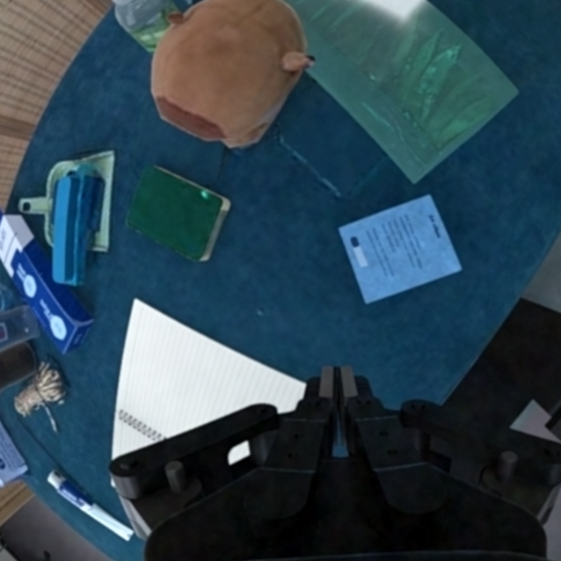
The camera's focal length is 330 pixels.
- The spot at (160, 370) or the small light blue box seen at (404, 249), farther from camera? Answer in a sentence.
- Checking the spot at (160, 370) against the small light blue box seen at (404, 249), the farther from the camera turns out to be the spot at (160, 370).
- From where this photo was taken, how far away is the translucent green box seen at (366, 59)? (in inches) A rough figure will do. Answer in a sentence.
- The distance from the camera to the translucent green box seen at (366, 59) is 9 inches.
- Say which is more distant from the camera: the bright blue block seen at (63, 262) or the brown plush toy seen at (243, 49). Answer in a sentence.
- Seen from the camera, of the bright blue block seen at (63, 262) and the brown plush toy seen at (243, 49) the further one is the bright blue block.
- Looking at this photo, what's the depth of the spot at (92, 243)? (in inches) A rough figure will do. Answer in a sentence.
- The spot at (92, 243) lies at roughly 16 inches from the camera.
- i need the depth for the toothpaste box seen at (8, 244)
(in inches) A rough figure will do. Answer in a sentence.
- The distance between the camera and the toothpaste box seen at (8, 244) comes out to 16 inches.
